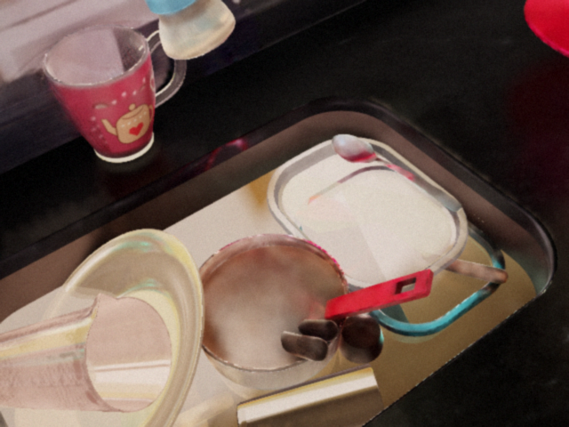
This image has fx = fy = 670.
> How far from the camera would you say the pale pink cup at pixel (132,334) is, in metres? No need to be exact. Just the number.
0.54
> the depth at the red handled utensil at pixel (391,294), in metres? No need to be exact. Just the number.
0.49
> Find the real distance, not the image one, between the brown handled table knife at pixel (462,267) and the red handled utensil at pixel (391,294). Measure in metres. No need to be exact. Just the number.
0.13
> Could you estimate how far the brown handled table knife at pixel (462,267) is from the camera, in metres? No need to be exact. Just the number.
0.59
> Depth reading at the red printed mug at pixel (117,82), in metres? No need to be exact. Just the number.
0.56
> Estimate the camera's range to the point at (266,173). Measure in metres. No need to be exact. Just the number.
0.70
> Looking at this photo, what's the depth of the point at (468,364), in metres? No need to be exact. Just the number.
0.47
> How far is the point at (285,276) from where the picture was taken, in metres? No need to be exact. Just the number.
0.57
